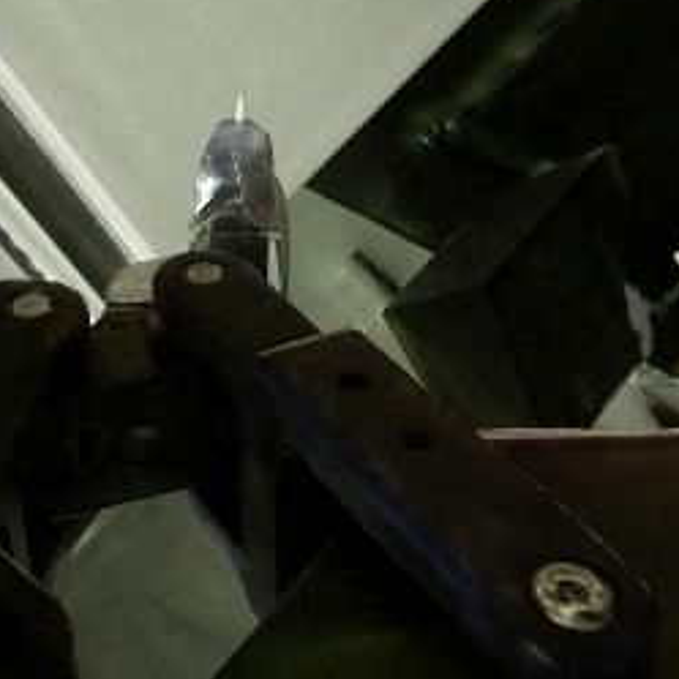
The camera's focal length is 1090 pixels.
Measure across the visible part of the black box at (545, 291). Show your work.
Physical size ≈ 21.8 cm
Endpoints: (466, 218), (635, 373)
Size in the image = sqrt((635 - 466)^2 + (373 - 218)^2) = 229 px
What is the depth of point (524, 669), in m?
0.071
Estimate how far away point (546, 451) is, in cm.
9.7
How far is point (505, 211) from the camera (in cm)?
97.7
